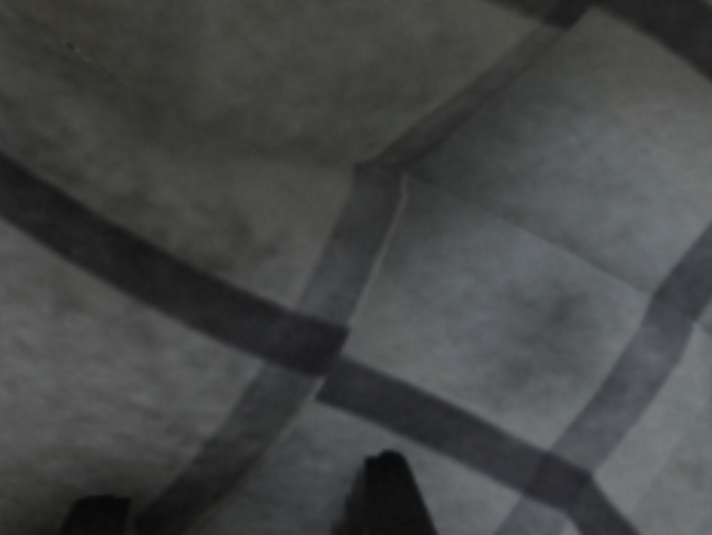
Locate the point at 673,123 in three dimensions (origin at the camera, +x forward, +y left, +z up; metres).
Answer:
(0.117, -0.022, 0.010)

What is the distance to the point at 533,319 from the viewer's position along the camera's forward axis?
4.76 inches

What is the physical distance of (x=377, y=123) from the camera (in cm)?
10.6

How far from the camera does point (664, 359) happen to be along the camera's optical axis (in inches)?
4.87

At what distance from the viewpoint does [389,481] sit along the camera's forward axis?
120 mm

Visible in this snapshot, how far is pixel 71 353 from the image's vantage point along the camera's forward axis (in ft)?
0.362

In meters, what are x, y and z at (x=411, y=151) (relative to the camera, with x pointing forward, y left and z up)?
(0.111, -0.004, 0.008)

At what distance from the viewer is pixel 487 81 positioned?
4.16 inches

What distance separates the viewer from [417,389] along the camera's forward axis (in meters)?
0.122

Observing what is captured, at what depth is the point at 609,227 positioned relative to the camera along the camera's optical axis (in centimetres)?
12.0

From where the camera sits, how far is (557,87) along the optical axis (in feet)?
0.368

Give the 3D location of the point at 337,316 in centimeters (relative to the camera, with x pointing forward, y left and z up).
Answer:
(11.4, 0.1, -0.3)
